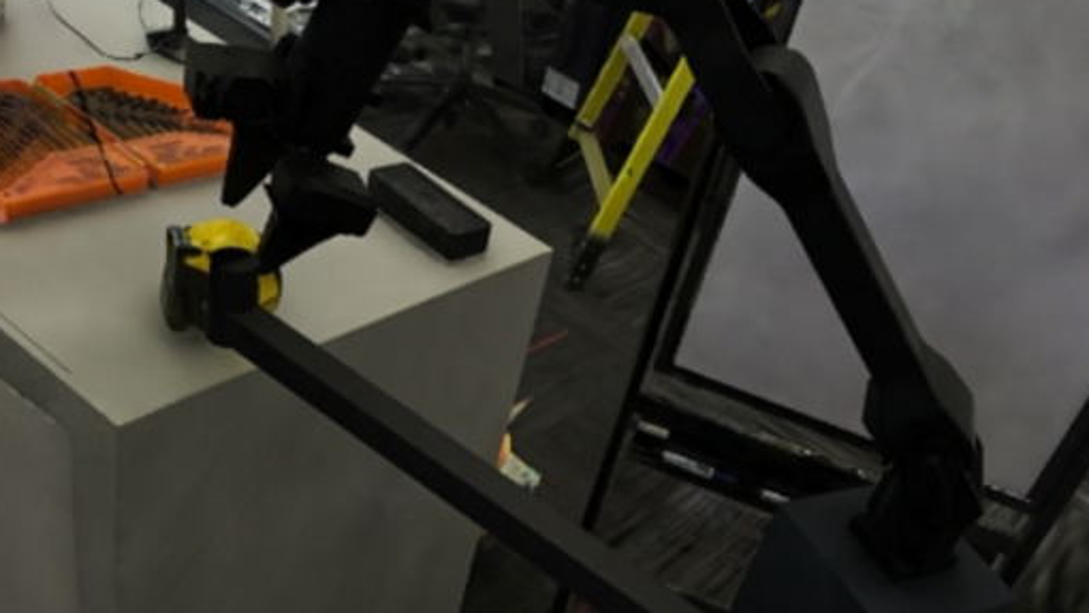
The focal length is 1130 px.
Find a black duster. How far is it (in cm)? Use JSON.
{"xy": [402, 201], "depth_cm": 102.3}
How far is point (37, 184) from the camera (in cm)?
89.3
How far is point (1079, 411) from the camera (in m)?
1.548
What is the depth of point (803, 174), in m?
0.705
